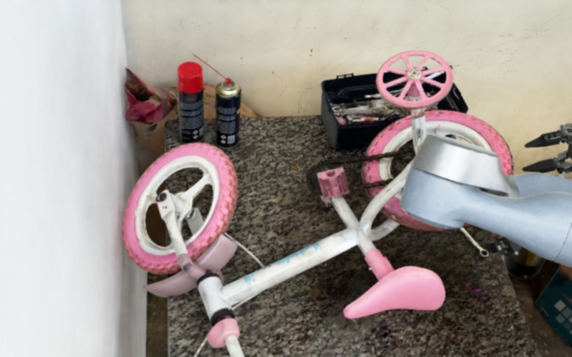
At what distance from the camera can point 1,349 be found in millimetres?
548

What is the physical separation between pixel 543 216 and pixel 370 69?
1.08 m

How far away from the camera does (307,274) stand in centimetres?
136.2

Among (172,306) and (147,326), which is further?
(147,326)

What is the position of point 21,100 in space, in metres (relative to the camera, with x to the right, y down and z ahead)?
(-0.244, -0.072, 0.640)

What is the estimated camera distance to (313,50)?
1.80 m

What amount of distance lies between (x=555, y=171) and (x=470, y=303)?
3.691 feet

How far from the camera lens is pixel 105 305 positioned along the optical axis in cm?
117.3

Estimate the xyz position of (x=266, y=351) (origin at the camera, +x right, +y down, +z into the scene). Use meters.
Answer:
(-0.036, 0.312, 1.248)

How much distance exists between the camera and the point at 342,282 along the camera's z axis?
1.35 meters

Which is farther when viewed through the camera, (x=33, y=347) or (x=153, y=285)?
(x=153, y=285)

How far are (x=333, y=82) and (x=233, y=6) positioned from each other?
31.2cm

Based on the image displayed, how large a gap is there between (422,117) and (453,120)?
0.13m

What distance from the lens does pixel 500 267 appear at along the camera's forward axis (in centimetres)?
140.9

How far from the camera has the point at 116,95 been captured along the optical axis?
1.46 m

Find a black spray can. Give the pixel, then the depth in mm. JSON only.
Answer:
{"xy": [190, 131], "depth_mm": 1514}

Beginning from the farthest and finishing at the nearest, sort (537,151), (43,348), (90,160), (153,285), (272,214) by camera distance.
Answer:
(537,151) → (272,214) → (153,285) → (90,160) → (43,348)

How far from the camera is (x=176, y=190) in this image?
1471 mm
